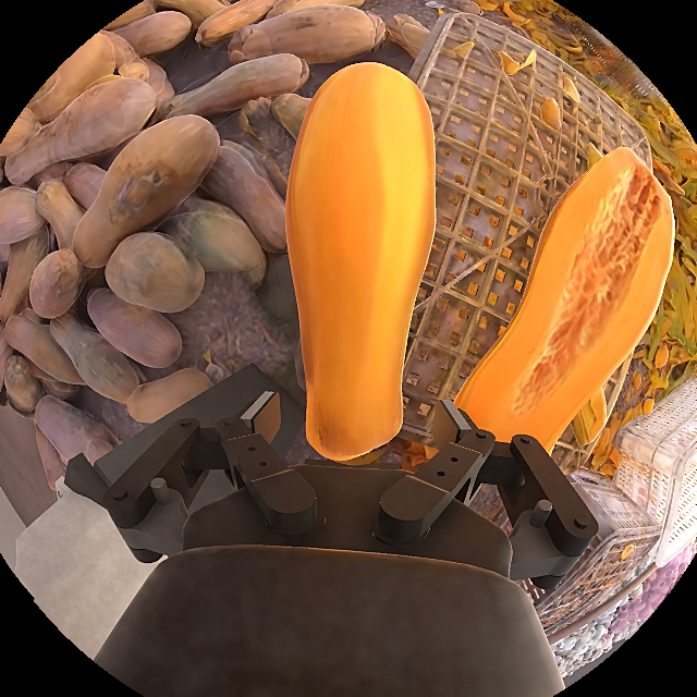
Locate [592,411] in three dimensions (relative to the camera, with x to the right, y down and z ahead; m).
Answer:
(0.251, 0.064, 0.203)

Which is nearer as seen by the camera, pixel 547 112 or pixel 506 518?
pixel 547 112

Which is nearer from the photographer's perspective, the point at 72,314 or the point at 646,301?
the point at 646,301

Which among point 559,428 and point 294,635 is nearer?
point 294,635

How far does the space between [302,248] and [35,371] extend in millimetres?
865

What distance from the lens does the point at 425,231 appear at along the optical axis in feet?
0.534

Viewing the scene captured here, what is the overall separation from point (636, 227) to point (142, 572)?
470mm

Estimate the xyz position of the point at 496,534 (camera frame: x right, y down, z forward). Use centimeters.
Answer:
(3.6, 4.5, 5.0)

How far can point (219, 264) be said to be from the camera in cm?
40.6

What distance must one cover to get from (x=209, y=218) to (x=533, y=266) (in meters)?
0.444

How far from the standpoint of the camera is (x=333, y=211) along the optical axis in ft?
0.435

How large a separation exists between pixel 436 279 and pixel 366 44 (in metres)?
0.593

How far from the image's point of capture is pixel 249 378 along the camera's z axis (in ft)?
1.456

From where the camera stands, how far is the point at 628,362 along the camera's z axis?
0.631 feet

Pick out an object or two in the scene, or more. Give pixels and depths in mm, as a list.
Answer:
- orange squash [339,240]: 138 mm
- blemished tan squash [163,178]: 281 mm

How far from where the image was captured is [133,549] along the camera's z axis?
0.159ft

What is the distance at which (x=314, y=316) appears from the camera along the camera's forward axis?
170 mm

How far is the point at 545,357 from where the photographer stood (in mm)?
150
